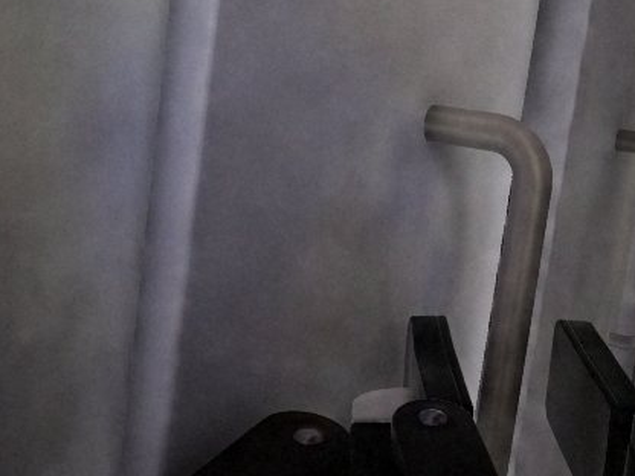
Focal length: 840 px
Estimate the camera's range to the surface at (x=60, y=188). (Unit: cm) 9 cm
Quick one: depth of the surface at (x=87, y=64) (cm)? 9 cm
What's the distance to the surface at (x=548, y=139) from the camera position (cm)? 22 cm
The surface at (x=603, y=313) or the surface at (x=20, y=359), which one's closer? The surface at (x=20, y=359)
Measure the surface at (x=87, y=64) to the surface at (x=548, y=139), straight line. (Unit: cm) 16 cm
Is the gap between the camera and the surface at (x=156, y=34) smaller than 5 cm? No
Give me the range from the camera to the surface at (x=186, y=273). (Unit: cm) 11 cm
